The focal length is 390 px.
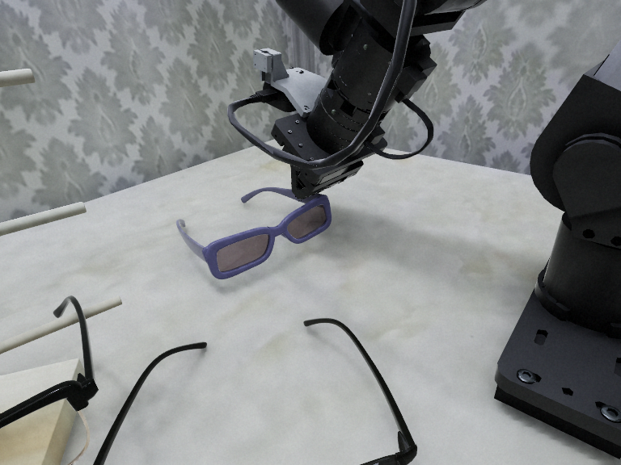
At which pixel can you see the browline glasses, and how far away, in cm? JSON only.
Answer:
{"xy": [30, 432], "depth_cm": 14.8}

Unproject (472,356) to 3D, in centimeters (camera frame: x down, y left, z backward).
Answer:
(8.5, -11.1, -27.1)

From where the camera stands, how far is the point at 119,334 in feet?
1.012

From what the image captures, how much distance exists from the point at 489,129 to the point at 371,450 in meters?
0.548

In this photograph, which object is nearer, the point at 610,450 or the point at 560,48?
the point at 610,450

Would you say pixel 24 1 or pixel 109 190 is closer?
pixel 24 1

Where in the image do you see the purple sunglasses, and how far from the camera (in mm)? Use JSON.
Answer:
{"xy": [297, 225], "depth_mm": 381}

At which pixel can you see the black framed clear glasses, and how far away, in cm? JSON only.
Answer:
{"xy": [406, 446], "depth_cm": 17.3}

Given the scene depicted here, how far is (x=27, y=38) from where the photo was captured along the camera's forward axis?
46.7 cm

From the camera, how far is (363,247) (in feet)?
1.320

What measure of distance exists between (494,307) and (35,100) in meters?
0.565

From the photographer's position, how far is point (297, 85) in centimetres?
36.5

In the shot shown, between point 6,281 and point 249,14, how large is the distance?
55.4 centimetres

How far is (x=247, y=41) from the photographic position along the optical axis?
0.694m

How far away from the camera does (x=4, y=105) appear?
1.539ft

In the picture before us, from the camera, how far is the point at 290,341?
11.52 inches

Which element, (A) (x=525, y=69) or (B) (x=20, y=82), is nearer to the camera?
(B) (x=20, y=82)

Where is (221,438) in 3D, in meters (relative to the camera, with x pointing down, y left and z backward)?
(0.119, 0.052, -0.228)

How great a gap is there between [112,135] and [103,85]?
6.8cm

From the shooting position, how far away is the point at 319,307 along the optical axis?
0.324m
